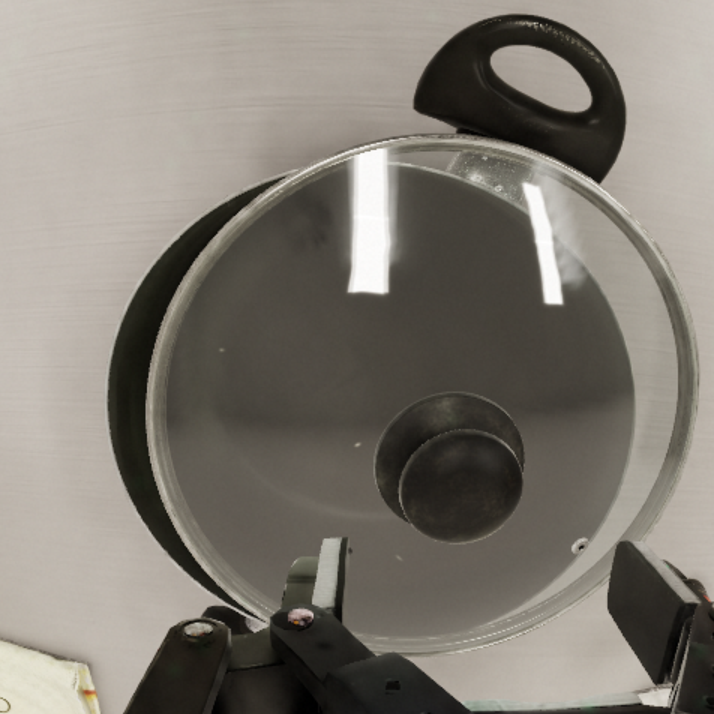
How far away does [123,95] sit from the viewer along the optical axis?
0.319 meters

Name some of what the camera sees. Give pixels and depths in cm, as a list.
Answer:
- black pot (498, 110): 21.7 cm
- glass pot lid (410, 396): 22.6 cm
- printed dish towel (44, 711): 49.6 cm

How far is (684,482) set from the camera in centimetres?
37.9

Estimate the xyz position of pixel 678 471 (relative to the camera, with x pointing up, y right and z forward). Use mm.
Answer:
(-50, 153, 266)

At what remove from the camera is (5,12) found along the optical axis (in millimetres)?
301

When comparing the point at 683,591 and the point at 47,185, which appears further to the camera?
the point at 47,185

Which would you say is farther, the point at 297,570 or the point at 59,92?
the point at 59,92

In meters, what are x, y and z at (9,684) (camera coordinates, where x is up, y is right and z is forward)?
(-0.312, -0.345, 0.487)

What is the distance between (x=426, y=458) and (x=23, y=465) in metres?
0.332

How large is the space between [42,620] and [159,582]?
137 mm

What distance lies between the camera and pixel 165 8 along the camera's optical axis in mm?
302

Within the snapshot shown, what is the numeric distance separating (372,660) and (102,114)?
336 mm

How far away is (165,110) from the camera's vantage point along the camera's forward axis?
322 mm

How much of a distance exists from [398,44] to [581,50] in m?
0.129

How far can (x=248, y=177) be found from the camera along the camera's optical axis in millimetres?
334

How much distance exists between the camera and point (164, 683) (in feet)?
0.278

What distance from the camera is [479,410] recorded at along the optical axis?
0.739 feet

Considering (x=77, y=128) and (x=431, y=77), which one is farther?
(x=77, y=128)
